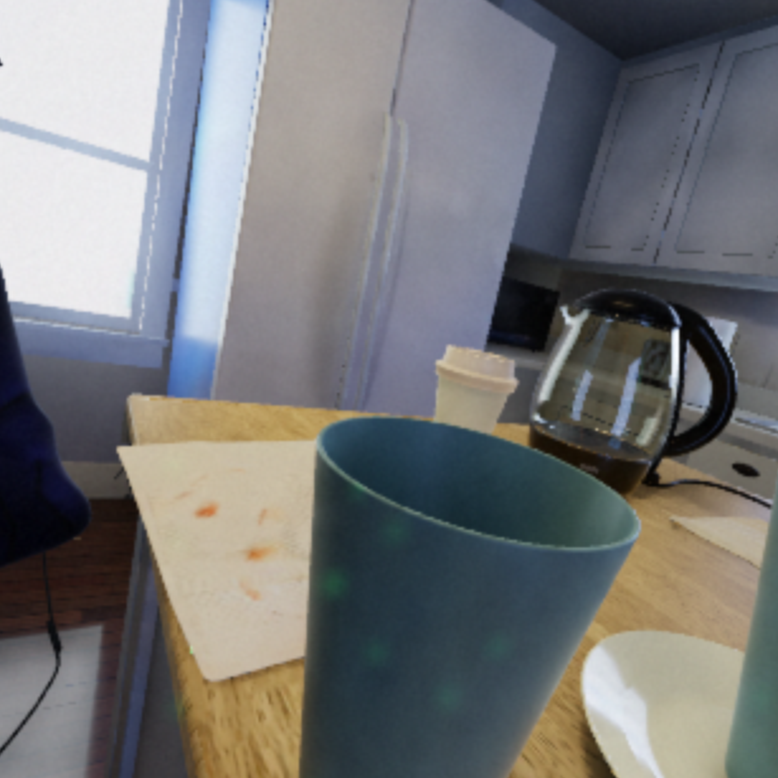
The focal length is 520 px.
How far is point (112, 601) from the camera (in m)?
1.54
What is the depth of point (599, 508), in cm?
15.3
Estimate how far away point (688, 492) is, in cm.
66.9
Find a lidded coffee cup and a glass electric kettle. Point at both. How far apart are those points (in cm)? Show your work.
Lidded coffee cup: pixel (482, 371), depth: about 52.9 cm
Glass electric kettle: pixel (637, 376), depth: about 55.1 cm
Difference across the image: about 16.8 cm
Depth difference = 55.1 - 52.9 = 2.2 cm
Straight-line distance = sqrt(difference across the image^2 + depth difference^2) = sqrt(16.8^2 + 2.2^2) = 16.9 cm
